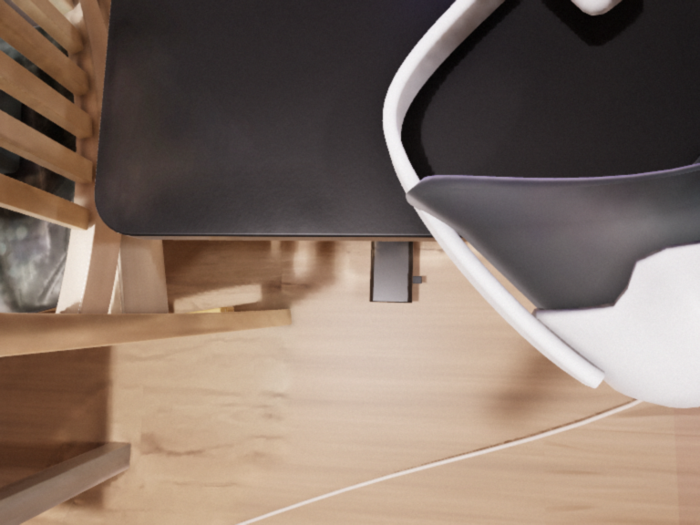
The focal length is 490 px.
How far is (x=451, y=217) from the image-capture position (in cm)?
17.3

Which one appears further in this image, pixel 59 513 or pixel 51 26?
pixel 59 513

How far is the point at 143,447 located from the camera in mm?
1035

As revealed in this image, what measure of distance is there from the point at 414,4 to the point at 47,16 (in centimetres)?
36.5

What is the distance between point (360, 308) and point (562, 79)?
77.4cm

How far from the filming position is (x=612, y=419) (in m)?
0.880

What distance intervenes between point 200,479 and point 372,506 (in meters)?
0.356

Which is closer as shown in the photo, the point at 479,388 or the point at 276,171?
the point at 276,171

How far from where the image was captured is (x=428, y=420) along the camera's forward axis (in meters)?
0.936

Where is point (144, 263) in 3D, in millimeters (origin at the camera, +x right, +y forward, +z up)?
(-255, 606, -2)

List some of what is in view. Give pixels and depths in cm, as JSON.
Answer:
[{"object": "headset", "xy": [644, 242], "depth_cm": 14.3}]

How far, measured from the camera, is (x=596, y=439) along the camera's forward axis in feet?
2.892

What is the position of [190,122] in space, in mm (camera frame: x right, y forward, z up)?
(-86, 264, 75)

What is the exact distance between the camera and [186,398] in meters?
1.028

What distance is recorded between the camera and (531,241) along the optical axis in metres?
0.156

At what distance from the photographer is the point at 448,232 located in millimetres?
187

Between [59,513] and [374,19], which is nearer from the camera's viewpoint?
[374,19]

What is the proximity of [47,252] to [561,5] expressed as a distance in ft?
1.861
